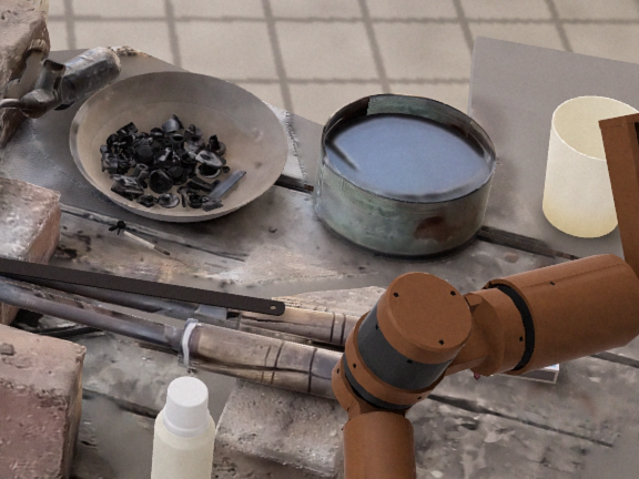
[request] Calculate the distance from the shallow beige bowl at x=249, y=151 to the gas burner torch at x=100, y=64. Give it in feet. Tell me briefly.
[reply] I'd say 0.6 ft.
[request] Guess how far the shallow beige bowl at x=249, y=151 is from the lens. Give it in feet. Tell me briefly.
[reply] That's 6.3 ft.
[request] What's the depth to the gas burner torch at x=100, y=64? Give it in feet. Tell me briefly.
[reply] About 6.4 ft.
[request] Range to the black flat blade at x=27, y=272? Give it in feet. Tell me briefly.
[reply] 5.4 ft.
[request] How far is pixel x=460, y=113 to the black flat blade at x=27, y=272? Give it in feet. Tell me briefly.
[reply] They're about 1.6 ft apart.
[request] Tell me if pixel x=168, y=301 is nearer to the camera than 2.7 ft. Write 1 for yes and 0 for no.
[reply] 0
